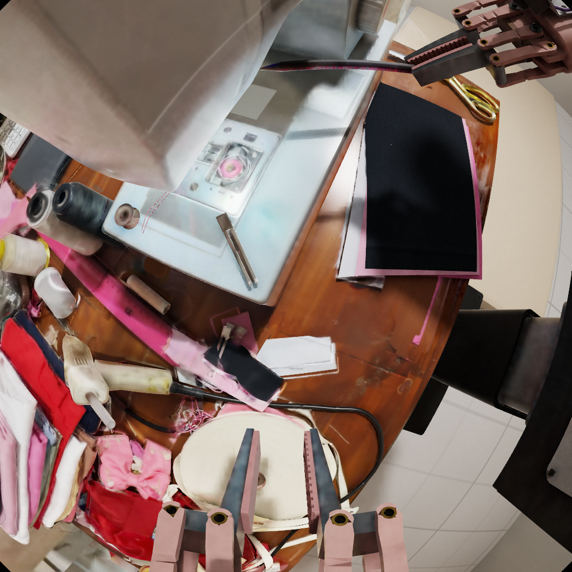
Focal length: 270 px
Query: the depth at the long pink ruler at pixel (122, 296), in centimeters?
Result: Roughly 28.1 centimeters.
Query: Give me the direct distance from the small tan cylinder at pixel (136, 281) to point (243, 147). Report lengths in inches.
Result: Somewhere around 7.3 inches.
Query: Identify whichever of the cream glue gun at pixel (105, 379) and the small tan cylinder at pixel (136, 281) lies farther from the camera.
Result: The small tan cylinder is further.
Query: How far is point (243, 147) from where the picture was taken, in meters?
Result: It's roughly 0.209 meters from the lens.
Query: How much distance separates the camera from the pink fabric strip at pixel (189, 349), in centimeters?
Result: 27.3 centimeters or so.
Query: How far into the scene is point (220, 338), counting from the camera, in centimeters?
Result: About 27.3 centimeters from the camera.
